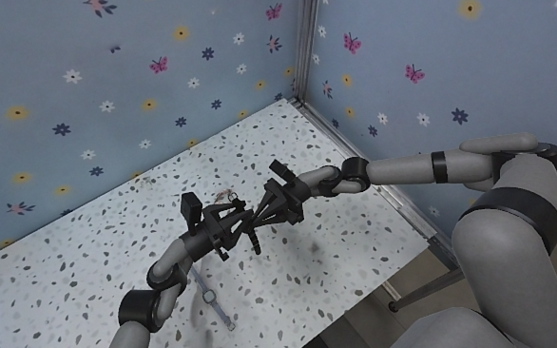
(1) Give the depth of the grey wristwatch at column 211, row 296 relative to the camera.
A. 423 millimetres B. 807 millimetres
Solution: B. 807 millimetres
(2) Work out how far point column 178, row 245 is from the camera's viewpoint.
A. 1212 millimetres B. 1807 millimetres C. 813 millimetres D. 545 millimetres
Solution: D. 545 millimetres
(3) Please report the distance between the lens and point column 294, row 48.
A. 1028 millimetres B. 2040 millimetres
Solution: A. 1028 millimetres
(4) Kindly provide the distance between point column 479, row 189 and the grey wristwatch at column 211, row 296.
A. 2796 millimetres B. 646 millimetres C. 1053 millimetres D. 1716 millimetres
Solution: B. 646 millimetres
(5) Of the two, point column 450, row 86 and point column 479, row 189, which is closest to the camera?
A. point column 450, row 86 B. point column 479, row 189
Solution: B. point column 479, row 189
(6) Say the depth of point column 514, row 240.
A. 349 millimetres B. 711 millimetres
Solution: A. 349 millimetres
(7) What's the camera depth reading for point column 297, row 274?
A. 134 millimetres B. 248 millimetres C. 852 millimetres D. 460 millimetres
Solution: C. 852 millimetres
